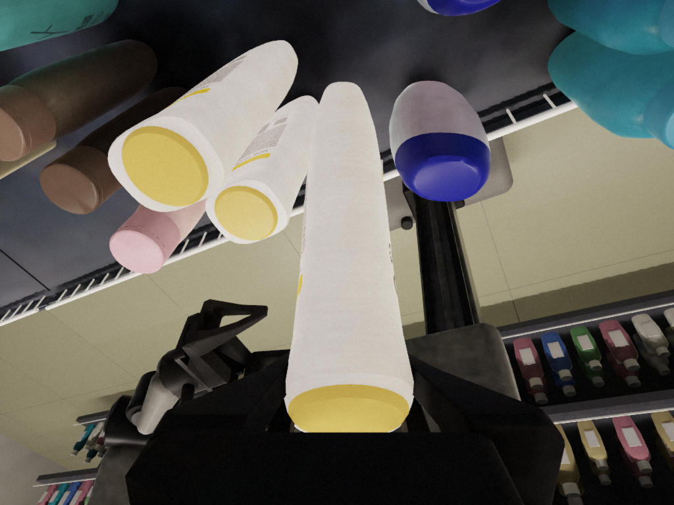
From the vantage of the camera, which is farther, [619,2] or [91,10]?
[91,10]

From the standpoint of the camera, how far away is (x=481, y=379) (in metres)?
0.473

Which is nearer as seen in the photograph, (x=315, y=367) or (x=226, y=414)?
(x=226, y=414)

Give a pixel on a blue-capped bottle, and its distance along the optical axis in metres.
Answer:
(454,116), 0.263 metres

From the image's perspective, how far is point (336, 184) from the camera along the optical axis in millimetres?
171

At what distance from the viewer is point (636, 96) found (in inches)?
8.45

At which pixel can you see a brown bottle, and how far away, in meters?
(74, 91), 0.263 meters

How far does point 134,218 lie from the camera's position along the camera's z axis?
0.275 m

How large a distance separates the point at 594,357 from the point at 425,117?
156.1 centimetres

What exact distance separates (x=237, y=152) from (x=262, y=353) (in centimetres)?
33.4

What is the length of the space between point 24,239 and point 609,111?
676 millimetres

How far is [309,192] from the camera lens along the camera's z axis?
0.180 metres

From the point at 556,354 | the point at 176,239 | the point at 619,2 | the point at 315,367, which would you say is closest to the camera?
the point at 315,367

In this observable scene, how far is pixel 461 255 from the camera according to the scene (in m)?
0.850

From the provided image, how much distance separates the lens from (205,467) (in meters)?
0.071

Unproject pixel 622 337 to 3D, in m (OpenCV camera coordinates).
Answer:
(1.071, 0.320, 1.440)

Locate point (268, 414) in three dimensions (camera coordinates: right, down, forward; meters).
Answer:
(-0.018, 0.043, 0.101)

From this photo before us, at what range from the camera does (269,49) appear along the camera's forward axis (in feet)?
0.927

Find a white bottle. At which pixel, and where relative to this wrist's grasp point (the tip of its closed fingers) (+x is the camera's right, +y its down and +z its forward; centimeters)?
[339, 330], offset (-0.3, -2.1, -3.4)

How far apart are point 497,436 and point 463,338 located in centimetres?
47.8
